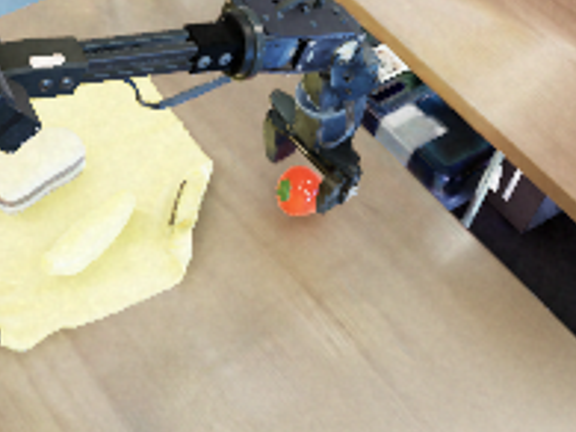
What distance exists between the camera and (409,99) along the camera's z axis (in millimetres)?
970

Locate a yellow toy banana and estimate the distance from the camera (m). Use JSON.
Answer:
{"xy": [107, 220], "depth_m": 0.827}

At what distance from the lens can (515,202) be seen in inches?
37.71

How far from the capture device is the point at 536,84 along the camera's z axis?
0.89 m

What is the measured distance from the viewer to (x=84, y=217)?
829 mm

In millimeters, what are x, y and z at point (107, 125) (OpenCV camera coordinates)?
(-160, -81, 923)

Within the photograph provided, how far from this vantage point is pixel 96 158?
89.9cm

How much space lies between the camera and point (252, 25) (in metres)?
0.68

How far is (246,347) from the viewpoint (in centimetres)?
81.9

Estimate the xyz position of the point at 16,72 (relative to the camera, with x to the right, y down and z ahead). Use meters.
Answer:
(-0.157, -0.084, 0.593)

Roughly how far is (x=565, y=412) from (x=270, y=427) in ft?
0.72

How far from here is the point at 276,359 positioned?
81.8cm
